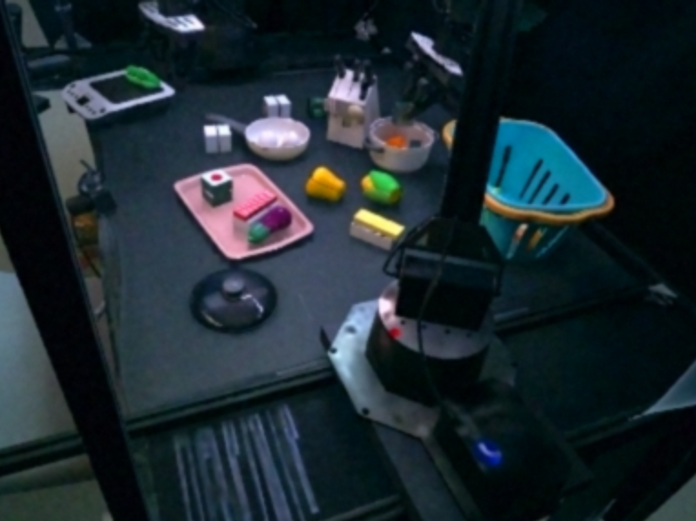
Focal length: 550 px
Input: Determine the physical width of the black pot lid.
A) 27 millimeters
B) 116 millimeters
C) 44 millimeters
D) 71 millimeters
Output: B) 116 millimeters
